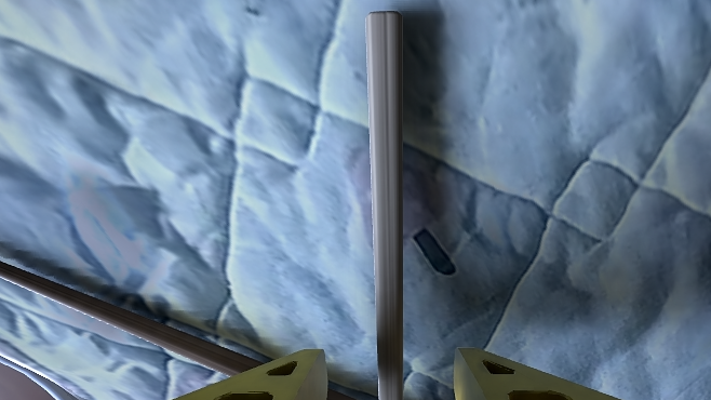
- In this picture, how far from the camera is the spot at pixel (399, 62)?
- Maybe 6.5 cm.
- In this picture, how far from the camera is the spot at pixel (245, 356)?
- Maybe 10.5 cm.
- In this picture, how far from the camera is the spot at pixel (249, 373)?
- Maybe 7.5 cm.
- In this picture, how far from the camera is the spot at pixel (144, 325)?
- Maybe 9.9 cm.
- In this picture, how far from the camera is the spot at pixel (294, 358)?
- Maybe 8.1 cm.
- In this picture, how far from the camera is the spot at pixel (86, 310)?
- Maybe 9.8 cm.
